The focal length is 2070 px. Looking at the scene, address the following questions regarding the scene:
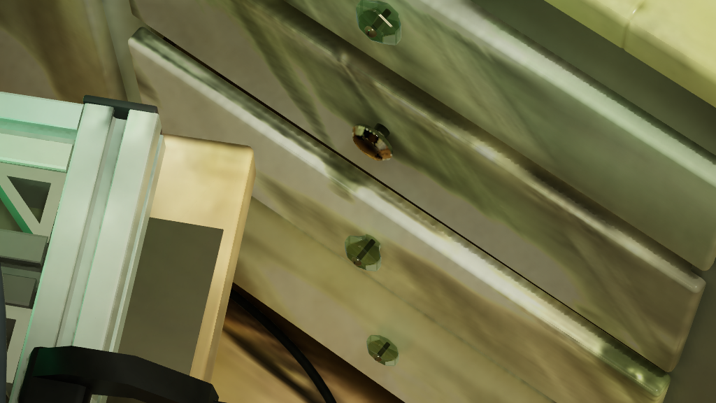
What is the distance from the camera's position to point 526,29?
1116mm

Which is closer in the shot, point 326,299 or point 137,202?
point 137,202

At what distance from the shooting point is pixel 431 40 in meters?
1.185

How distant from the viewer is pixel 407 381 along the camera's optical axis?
5.633 feet

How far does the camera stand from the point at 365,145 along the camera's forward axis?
1.319 meters

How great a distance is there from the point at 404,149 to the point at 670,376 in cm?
23.5

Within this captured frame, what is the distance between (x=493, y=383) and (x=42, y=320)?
25.98 inches

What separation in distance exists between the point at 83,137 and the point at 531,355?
525mm

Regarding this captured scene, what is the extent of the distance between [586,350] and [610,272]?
0.119m

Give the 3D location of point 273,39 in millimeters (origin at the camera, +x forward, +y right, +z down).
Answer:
(1330, -54, -104)

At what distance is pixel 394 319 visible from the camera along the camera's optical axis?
161.4 cm

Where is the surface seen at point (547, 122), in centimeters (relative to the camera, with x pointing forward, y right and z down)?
(117.1, 10.8, -4.5)

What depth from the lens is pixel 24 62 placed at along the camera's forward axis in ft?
5.585

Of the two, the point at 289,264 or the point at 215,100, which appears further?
the point at 289,264

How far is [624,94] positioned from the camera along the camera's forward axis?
1103 mm

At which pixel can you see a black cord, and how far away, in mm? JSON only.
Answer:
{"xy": [309, 370], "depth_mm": 1902}

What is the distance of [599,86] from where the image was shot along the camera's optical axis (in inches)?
44.31

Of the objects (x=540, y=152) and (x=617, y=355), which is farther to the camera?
(x=617, y=355)
